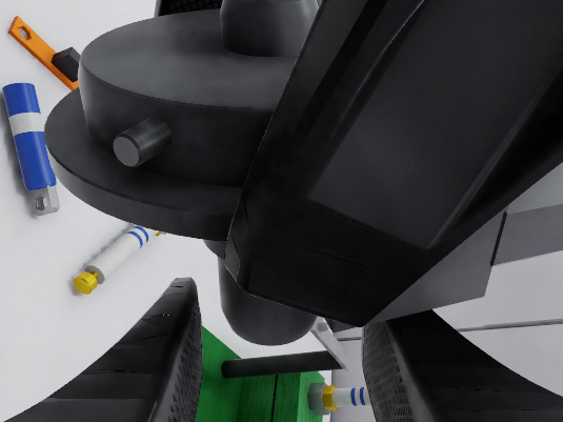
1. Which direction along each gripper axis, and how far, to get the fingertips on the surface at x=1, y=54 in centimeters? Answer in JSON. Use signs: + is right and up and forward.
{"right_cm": -14.6, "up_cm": 3.1, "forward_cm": 20.6}
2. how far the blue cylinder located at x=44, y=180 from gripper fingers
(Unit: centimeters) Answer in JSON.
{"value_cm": 20.8}
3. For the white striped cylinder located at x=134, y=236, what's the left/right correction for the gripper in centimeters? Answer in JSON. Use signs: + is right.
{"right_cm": -8.8}
